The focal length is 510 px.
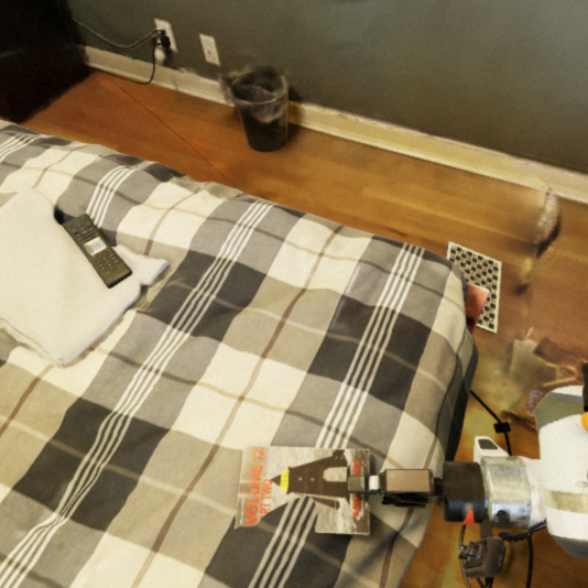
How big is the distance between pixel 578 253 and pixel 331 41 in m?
1.178

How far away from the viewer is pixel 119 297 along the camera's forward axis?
2.873ft

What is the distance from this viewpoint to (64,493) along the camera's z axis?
712mm

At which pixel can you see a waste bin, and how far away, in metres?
(257,118), 2.011 metres

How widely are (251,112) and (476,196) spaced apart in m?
0.920

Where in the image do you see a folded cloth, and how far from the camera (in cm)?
(54, 318), 86.1 cm

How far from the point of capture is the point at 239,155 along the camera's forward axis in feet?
7.065

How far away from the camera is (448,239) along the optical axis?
178.0 cm

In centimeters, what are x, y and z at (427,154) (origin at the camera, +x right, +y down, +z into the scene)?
(54.5, -56.3, 204.4)

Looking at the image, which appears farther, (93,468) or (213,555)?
(93,468)

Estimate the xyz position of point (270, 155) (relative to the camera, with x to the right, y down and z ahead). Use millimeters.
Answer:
(-94, -572, 2139)

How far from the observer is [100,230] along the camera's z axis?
1.021m

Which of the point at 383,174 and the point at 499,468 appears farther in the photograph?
the point at 383,174

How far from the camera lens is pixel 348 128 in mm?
2142

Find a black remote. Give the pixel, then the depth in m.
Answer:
(102, 258), 0.953 m

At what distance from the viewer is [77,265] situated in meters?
0.957

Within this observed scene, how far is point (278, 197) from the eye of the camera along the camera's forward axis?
6.494ft

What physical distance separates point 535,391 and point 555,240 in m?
0.625

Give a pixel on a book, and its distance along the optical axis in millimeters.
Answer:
(279, 481), 663 millimeters

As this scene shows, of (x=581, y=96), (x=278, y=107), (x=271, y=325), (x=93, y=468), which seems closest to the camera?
(x=93, y=468)

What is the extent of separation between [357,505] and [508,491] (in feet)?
0.614
